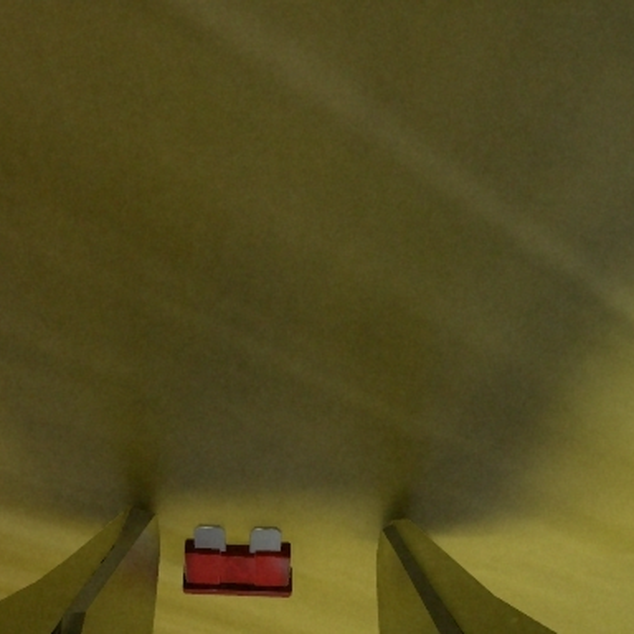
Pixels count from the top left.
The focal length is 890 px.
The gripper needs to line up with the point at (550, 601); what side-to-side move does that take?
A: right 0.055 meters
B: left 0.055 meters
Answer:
A: right 0.055 meters
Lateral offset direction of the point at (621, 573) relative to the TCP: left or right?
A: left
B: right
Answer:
B: right
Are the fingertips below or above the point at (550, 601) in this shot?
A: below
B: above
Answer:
B: above
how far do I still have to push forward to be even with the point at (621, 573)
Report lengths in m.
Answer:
0.005 meters.
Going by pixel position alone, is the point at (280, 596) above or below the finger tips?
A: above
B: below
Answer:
B: below
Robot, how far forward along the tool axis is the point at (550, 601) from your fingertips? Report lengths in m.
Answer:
0.008 meters.
